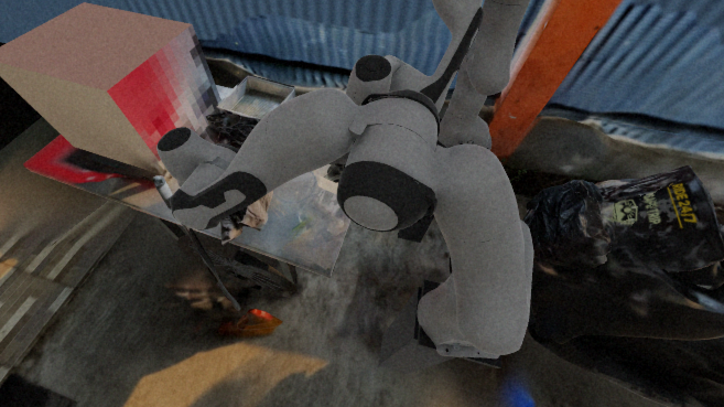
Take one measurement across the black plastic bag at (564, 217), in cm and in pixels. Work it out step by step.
Physical size: about 28.3 cm
Edge pixels: (559, 185), (573, 269)
Size in the image = sqrt((573 - 559)^2 + (269 - 185)^2) = 85 px
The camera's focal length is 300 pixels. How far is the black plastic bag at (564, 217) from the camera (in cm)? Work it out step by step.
Distance from the camera = focal length * physical size / size in the image = 300 * 28.3 / 85 = 99.9 cm
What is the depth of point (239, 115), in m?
1.209
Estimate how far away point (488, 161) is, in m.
0.358
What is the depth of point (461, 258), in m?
0.447
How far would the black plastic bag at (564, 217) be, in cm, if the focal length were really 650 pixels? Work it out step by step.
Distance from the camera = focal length * physical size / size in the image = 650 * 28.3 / 85 = 216.4 cm
